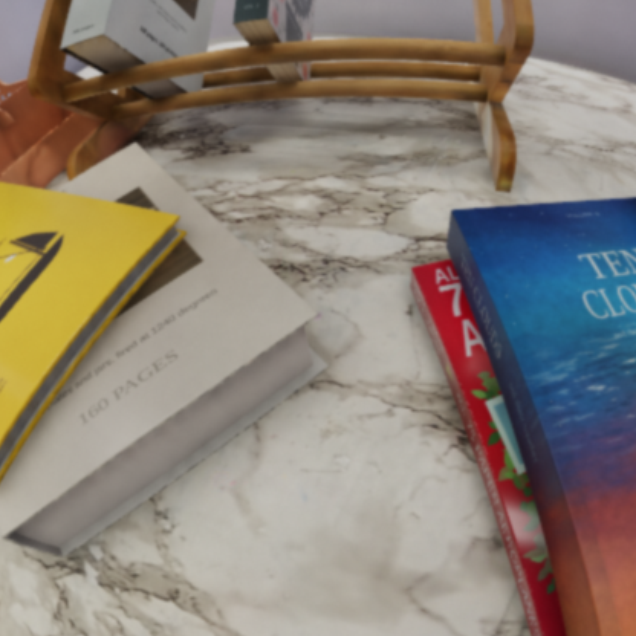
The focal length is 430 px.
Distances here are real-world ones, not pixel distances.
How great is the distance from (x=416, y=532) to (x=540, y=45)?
0.61 meters

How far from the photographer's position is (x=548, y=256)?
17.1cm

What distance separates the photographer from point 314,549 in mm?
150

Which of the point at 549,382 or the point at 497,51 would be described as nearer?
the point at 549,382

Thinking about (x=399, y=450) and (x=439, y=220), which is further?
(x=439, y=220)

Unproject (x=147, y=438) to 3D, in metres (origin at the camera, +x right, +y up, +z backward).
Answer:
(-0.065, -0.045, -0.152)

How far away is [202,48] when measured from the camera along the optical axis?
34.0 cm

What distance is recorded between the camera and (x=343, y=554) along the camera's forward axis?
0.484 feet

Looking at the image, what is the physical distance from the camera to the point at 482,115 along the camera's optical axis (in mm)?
309

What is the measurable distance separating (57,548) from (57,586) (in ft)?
0.06

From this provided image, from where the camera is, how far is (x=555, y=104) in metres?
0.35

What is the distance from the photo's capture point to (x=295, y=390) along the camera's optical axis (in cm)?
19.2

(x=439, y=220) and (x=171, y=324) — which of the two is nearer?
(x=171, y=324)

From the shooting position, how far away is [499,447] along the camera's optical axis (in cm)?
15.0

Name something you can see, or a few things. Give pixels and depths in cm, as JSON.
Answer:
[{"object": "red book", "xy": [509, 512], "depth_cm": 13.4}, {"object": "thick white book", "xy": [130, 23], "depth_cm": 23.5}, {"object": "wooden shelf", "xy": [51, 80], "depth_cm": 26.2}, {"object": "thick pale book", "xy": [66, 480], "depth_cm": 13.2}]

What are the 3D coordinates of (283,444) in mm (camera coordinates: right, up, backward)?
(-15, -54, -179)

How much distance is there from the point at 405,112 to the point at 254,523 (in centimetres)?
34.2
